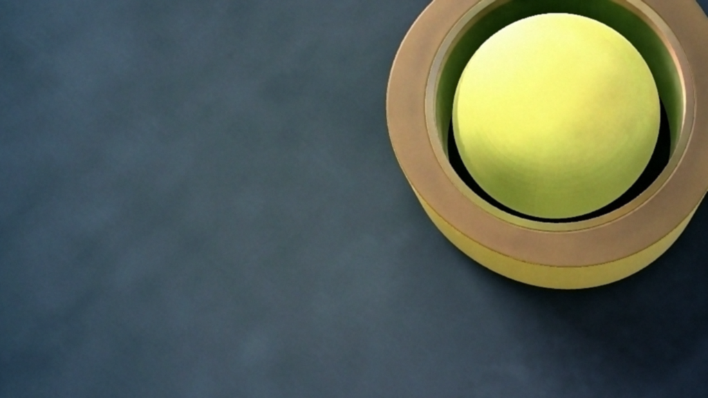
I'd like to know the distance between the bright yellow ball at pixel (559, 104) and the surface at (594, 380).
A. 100 mm B. 50 mm C. 25 mm D. 199 mm
-> A
I'd like to know the distance between the surface at (449, 175) and the surface at (335, 142).
A. 34 mm B. 71 mm C. 149 mm D. 312 mm
-> B
I'd like to know the distance between the surface at (539, 227) and the surface at (231, 159).
A. 219 mm B. 125 mm
-> B
I'd like to know the distance between the surface at (508, 138) and the surface at (41, 164).
A. 301 mm B. 494 mm C. 183 mm
-> C
Which one is more in the foreground, the surface at (231, 159) or the bright yellow ball at pixel (559, 104)?
A. the bright yellow ball at pixel (559, 104) B. the surface at (231, 159)
-> A
So how far away from us is the surface at (335, 142) in this picture?
A. 632 mm B. 423 mm
-> B
Need the closer of the surface at (508, 138) and the surface at (41, 164) to the camera.
A. the surface at (41, 164) B. the surface at (508, 138)
-> B
